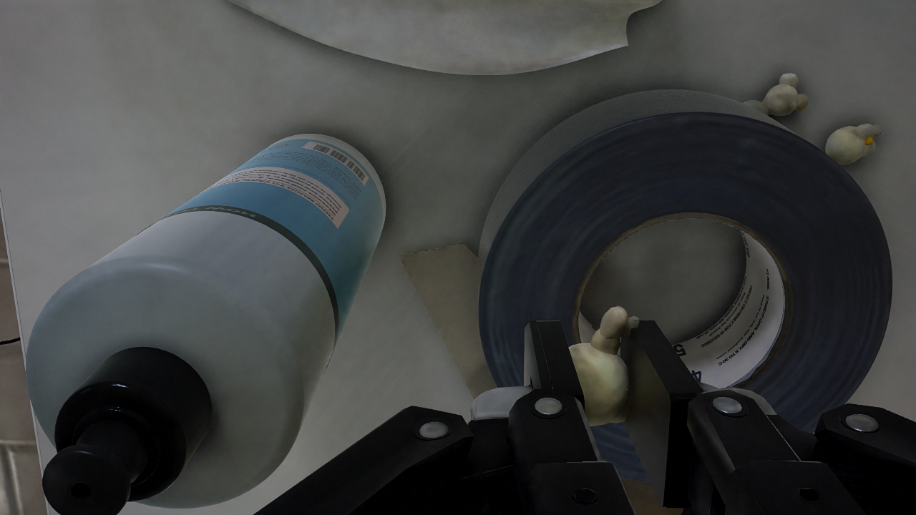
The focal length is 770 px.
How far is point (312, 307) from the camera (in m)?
0.191
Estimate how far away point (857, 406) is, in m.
0.122
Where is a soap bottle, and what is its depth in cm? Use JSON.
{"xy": [305, 260], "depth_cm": 20.1}
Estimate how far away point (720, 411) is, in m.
0.121
